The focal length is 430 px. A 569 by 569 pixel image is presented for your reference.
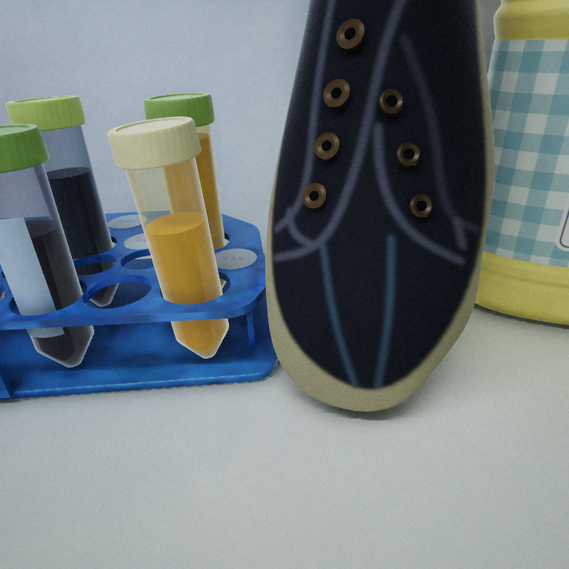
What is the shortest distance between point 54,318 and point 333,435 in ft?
0.424

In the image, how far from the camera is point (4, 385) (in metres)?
0.200

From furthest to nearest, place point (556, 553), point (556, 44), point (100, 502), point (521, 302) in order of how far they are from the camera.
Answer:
point (521, 302), point (556, 44), point (100, 502), point (556, 553)

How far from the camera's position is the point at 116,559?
0.467 feet

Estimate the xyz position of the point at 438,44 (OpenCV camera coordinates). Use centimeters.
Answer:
(5.2, -8.2, 14.7)

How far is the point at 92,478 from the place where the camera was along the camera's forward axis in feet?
0.557

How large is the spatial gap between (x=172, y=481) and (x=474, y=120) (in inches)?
7.03

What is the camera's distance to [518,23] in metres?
0.194

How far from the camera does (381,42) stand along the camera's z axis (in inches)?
5.67

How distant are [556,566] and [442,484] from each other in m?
0.039

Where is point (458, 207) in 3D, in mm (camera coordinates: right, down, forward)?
(65, -29, 162)

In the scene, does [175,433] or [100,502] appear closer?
[100,502]

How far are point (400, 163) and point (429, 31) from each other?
0.043m

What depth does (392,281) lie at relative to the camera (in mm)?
162

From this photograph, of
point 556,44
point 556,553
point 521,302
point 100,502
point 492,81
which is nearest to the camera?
point 556,553

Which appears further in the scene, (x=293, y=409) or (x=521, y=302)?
(x=521, y=302)

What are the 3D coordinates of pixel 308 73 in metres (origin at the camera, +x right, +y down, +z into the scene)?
(0.009, -0.079, 0.162)

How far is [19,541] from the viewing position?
149 mm

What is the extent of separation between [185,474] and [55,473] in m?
0.053

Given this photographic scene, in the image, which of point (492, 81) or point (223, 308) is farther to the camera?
point (492, 81)

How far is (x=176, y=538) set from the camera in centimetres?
14.8

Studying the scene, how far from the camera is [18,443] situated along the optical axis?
0.610 ft

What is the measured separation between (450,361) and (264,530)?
0.414 ft
